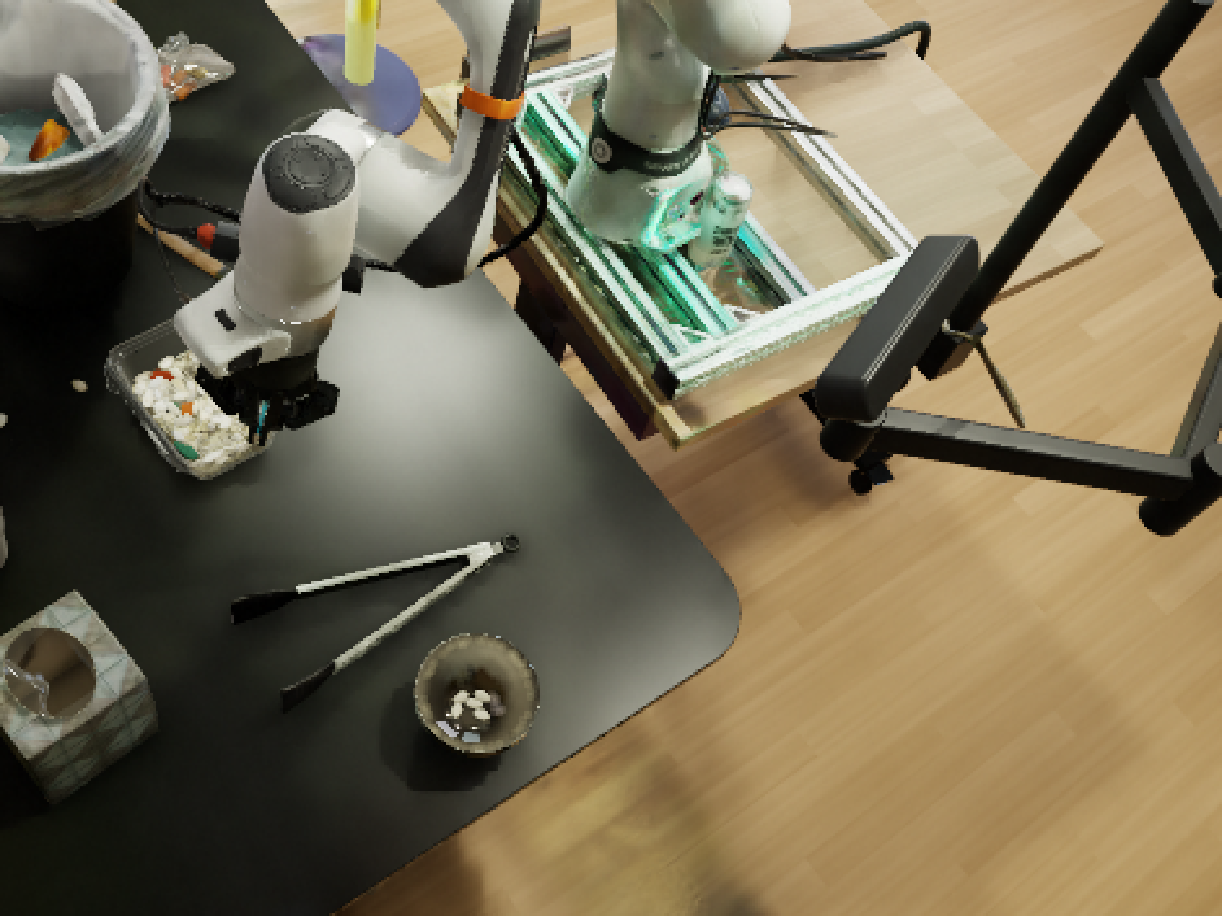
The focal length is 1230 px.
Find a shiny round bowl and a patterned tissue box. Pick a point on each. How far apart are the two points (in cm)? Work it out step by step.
Shiny round bowl: at (481, 665), depth ~ 124.3 cm
Patterned tissue box: at (45, 686), depth ~ 105.5 cm
Gap in the image plane ~ 36.4 cm
Depth gap = 124.3 - 105.5 = 18.8 cm
Straight-line distance = sqrt(gap in the image plane**2 + depth gap**2) = sqrt(36.4**2 + 18.8**2) = 41.0 cm
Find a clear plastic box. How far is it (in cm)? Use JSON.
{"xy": [164, 338], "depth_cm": 134.6}
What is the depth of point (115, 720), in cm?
107.5
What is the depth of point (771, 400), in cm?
145.5
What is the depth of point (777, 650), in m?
2.12
